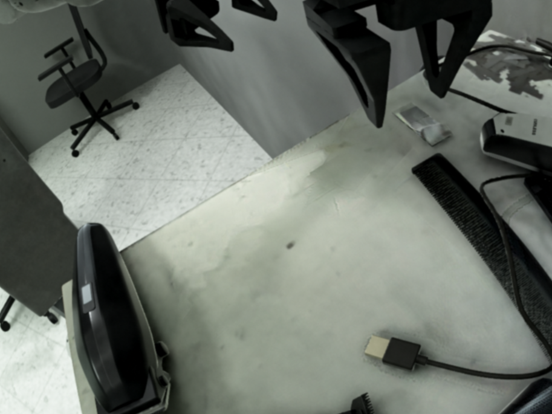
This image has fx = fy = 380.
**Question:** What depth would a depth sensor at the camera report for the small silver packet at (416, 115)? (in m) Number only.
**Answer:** 0.311

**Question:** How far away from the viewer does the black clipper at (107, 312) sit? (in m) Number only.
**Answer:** 0.211

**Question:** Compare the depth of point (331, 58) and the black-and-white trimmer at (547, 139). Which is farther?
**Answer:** point (331, 58)

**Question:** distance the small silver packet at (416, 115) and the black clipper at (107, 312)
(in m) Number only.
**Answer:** 0.287

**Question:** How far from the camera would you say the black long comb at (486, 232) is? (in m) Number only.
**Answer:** 0.220

